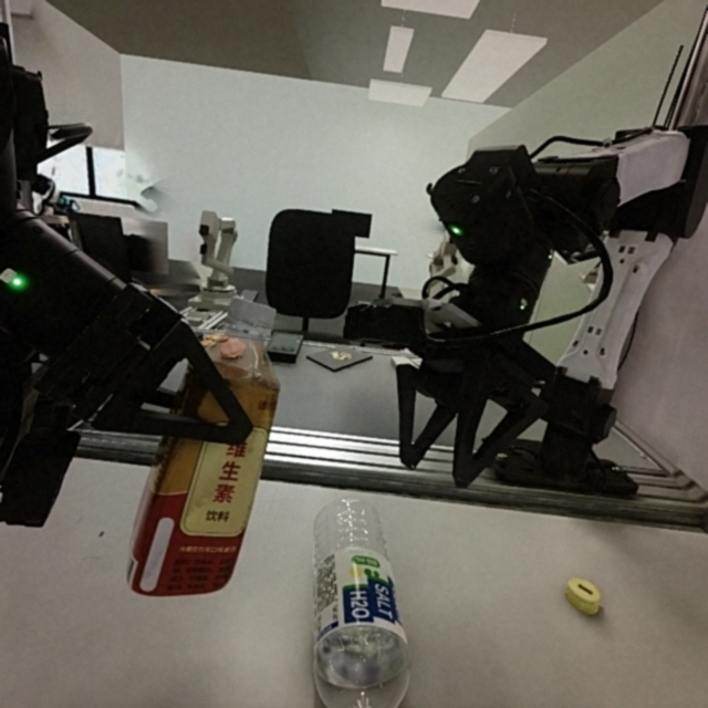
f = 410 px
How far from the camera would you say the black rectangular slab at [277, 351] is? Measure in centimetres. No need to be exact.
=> ~90 cm.
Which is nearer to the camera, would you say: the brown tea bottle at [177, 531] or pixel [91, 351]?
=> Pixel [91, 351].
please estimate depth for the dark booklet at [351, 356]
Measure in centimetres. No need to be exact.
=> ~98 cm.
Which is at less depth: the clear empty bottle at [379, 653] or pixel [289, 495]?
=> The clear empty bottle at [379, 653].
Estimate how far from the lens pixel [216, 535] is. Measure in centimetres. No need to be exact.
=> ~25 cm.
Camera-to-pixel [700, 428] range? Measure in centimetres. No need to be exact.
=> ~59 cm.
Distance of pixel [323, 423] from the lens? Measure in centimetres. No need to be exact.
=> ~67 cm.
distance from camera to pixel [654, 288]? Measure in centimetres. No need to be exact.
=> ~73 cm.
